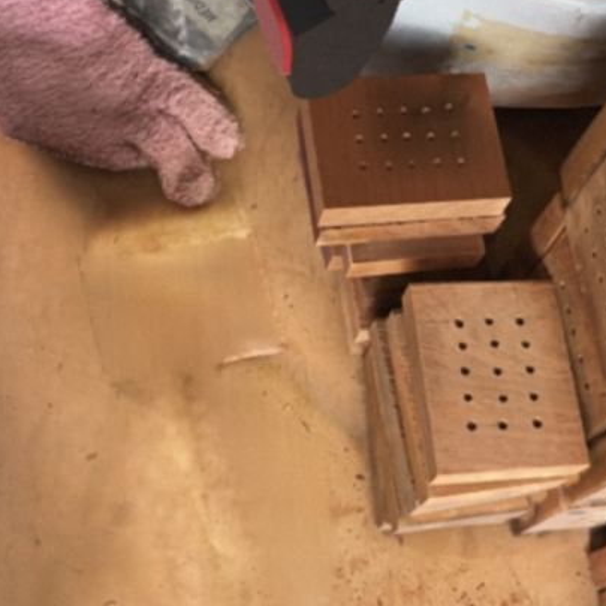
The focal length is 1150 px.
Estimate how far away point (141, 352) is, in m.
0.596
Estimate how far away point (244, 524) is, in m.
0.571
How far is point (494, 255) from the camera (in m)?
0.657
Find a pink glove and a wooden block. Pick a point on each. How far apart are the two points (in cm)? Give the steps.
Pink glove: at (86, 111), depth ≈ 62.7 cm
Wooden block: at (496, 382), depth ≈ 50.3 cm
Offset in the image plane ≈ 24.6 cm
Depth offset = 62.7 - 50.3 = 12.4 cm
Total distance = sqrt(offset in the image plane^2 + depth offset^2) = sqrt(24.6^2 + 12.4^2) = 27.5 cm
